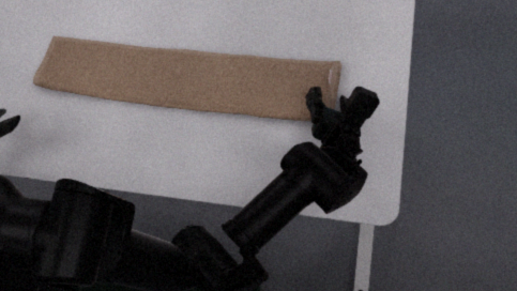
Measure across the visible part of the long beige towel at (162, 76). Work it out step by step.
Actual size ≈ 78.2 cm
Edge pixels: (39, 66), (337, 92)
Apparent size = sqrt((337 - 39)^2 + (92 - 66)^2) = 299 px
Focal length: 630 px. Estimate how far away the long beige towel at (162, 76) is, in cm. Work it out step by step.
Depth = focal length * actual size / apparent size = 630 * 78.2 / 299 = 164.8 cm
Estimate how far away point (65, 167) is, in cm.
156.0
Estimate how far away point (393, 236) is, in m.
2.024
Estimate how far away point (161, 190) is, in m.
1.457
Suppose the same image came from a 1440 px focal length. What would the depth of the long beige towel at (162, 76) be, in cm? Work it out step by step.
Depth = focal length * actual size / apparent size = 1440 * 78.2 / 299 = 376.6 cm
